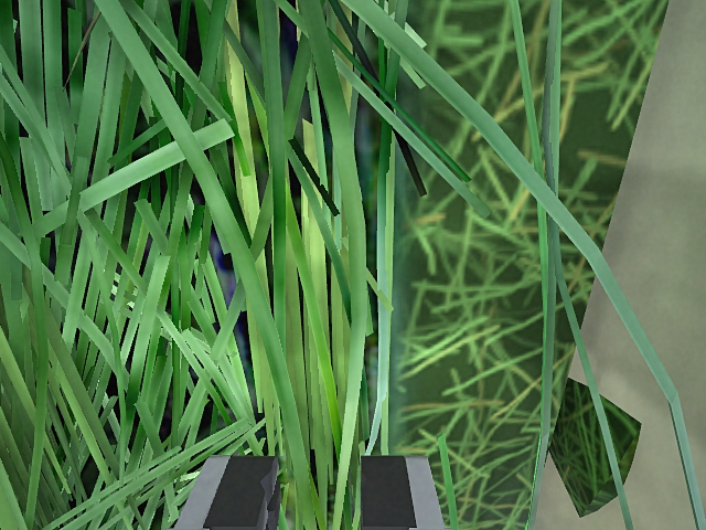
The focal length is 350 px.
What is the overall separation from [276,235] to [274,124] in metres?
0.04

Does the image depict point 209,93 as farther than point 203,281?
No

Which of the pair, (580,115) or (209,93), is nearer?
(209,93)

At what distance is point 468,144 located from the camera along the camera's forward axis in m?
0.13

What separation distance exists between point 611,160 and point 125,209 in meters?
0.20

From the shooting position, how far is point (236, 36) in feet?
0.38

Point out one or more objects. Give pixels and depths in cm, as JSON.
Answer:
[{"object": "long green leaf", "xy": [235, 77], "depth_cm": 11.9}]

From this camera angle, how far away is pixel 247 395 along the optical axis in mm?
175

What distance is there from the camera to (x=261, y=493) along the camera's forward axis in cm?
6.8

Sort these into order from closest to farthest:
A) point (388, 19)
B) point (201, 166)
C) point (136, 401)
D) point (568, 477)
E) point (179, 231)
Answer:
point (388, 19), point (201, 166), point (179, 231), point (136, 401), point (568, 477)

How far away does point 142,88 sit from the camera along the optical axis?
0.12 m

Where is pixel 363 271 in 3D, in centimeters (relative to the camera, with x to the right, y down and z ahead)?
(0.3, 0.2, 10.2)

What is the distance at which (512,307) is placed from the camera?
0.16 m

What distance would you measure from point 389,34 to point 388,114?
0.02 meters

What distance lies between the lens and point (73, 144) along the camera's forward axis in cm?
12.0

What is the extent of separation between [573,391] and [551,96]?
0.622ft

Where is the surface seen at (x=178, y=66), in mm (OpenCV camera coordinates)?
(-55, -62, 111)

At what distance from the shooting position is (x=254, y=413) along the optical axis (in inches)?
7.16
